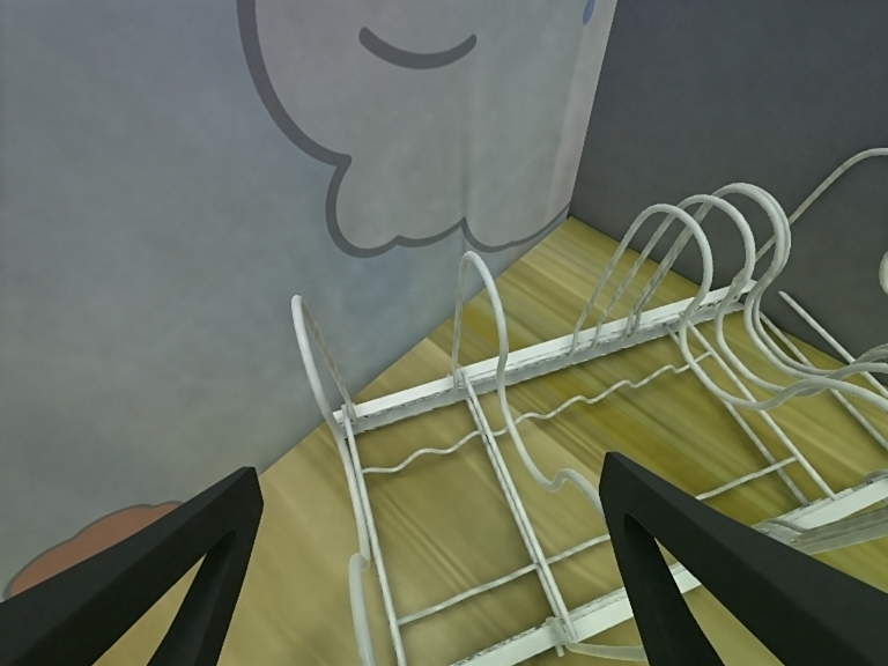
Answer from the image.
In the direction the gripper is pointing, how far off is the white wire rack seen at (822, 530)?
(1) 1.8 inches (2) 2.8 inches
2
how far to point (179, 5) from gripper tips in each direction
(1) left: 2.9 inches, down: 4.5 inches and forward: 3.0 inches (2) right: 2.9 inches, down: 4.5 inches and forward: 3.0 inches (3) left: 2.9 inches, up: 4.5 inches and forward: 3.0 inches (4) right: 2.9 inches, up: 4.5 inches and forward: 3.0 inches
3
The white wire rack left of the gripper?
(1) Yes (2) No
2
How far does point (391, 417) sit to either side of the jaws?
(1) left: 1.4 inches (2) right: 1.4 inches
1
How far is point (448, 641) from my fingertips?
(1) 4.2 inches (2) 8.4 inches
2
how far away is point (391, 417) from the camera in this shot
(1) 13.3 inches (2) 27.6 inches (3) 9.2 inches (4) 19.1 inches
1
